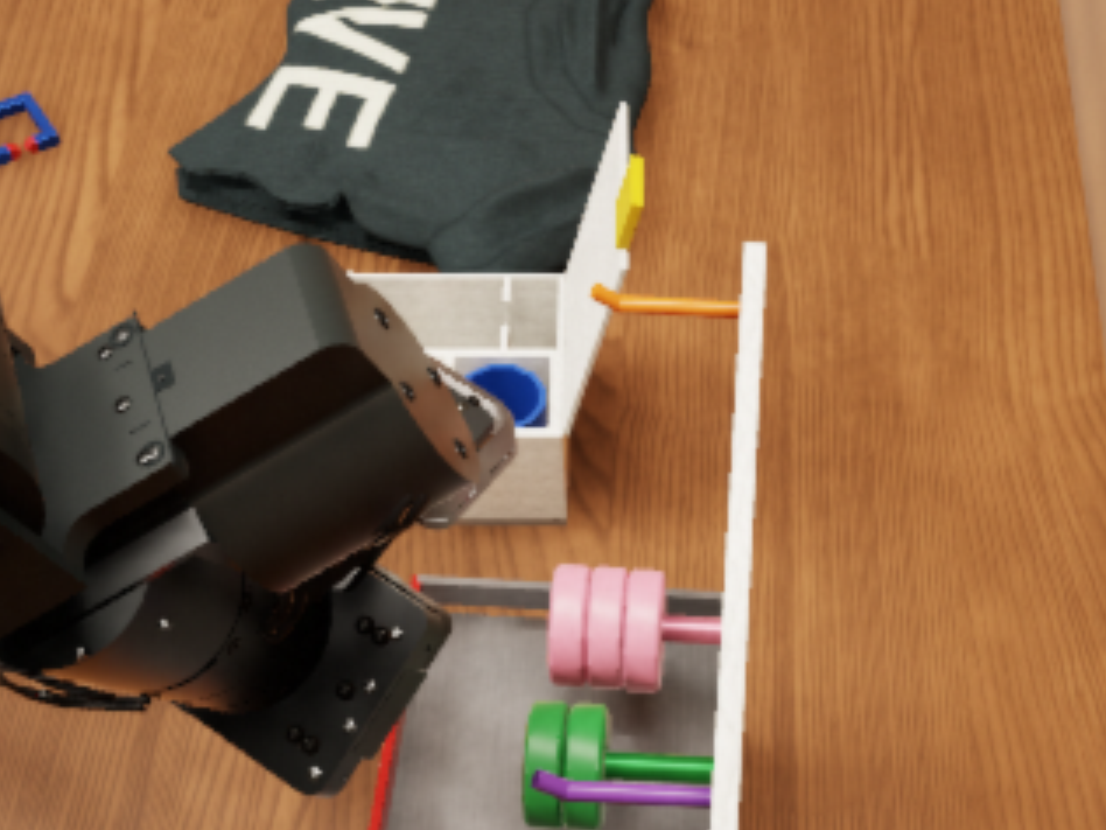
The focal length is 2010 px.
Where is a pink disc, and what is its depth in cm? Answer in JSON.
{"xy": [565, 656], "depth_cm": 75.3}
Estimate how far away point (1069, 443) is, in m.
1.01
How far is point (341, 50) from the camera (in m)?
1.10
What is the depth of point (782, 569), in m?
0.96
